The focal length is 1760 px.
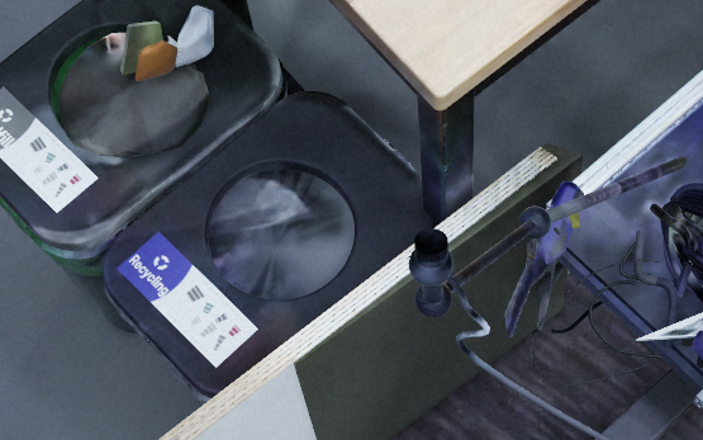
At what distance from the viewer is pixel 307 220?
7.924 feet

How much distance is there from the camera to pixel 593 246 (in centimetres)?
197.1

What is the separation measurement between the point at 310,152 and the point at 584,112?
28.81 inches

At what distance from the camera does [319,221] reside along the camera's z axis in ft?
7.92

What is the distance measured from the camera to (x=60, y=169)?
2.43 metres

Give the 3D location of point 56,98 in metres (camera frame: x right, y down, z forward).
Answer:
(-0.418, -0.172, 2.513)

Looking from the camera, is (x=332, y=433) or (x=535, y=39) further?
(x=332, y=433)

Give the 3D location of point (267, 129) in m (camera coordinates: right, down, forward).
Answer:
(-0.115, -0.124, 2.435)

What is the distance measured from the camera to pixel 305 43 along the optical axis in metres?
3.07

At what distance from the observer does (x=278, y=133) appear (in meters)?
2.43

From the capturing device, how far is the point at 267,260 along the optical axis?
94.39 inches

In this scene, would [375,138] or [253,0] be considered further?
[253,0]

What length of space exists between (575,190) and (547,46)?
112.3cm

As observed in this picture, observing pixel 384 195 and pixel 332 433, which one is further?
pixel 332 433

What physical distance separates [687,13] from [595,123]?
0.879ft

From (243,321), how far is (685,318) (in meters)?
0.65

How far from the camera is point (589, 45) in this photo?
3035mm

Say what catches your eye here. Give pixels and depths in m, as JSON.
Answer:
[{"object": "bin", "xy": [138, 93], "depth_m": 2.438}]
